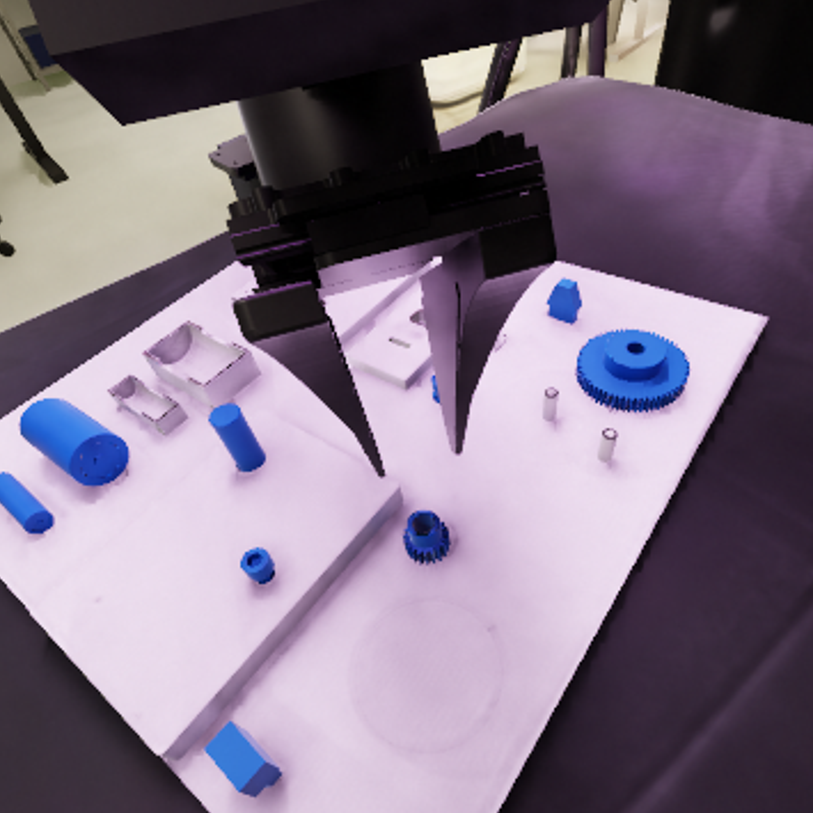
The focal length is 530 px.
What is the real-world size of the large blue cylinder at (51,427) at its longest?

0.065 m

Is the large blue cylinder at (51,427) small enough across to fit a 0.08 m opening? Write 1 for yes and 0 for no.

1

Does the large blue round gear at (626,383) stretch wider than 0.15 m? Write 1 for yes and 0 for no.

0

What is the depth value of the blue peg at (239,447)?

0.269 m

